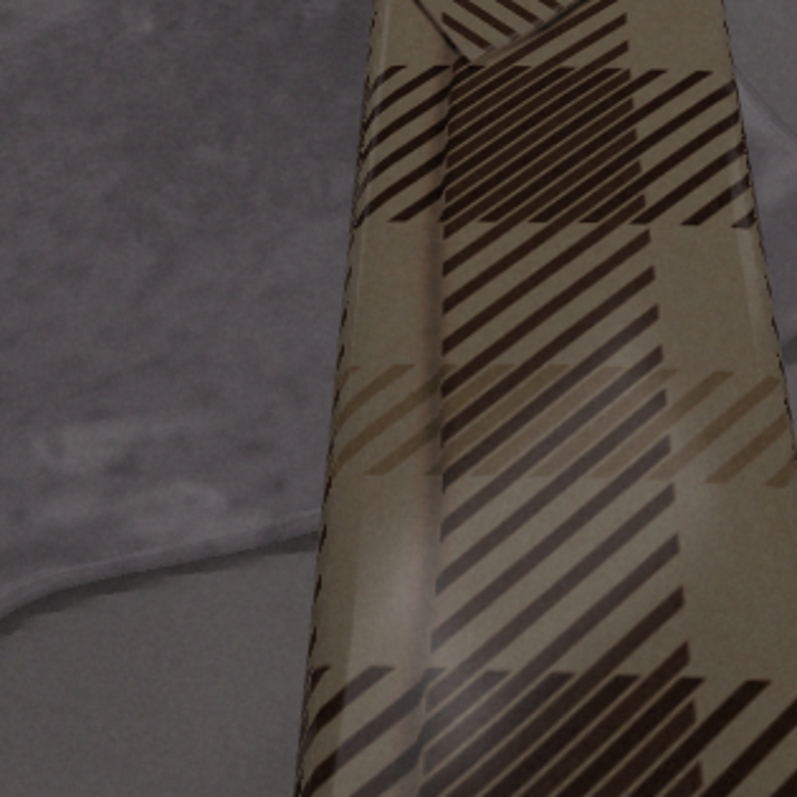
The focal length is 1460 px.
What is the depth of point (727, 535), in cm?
9.1
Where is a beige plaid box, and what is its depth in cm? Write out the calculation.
Pixel: (565, 231)
Edge pixels: (334, 376), (784, 376)
Apparent size = 784 − 334 = 450 px
Physical size ≈ 3.0 cm
Depth = focal length × physical size ÷ apparent size = 1460 × 3.0 ÷ 450 = 9.7 cm
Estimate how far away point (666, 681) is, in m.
0.08
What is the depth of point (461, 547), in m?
0.09
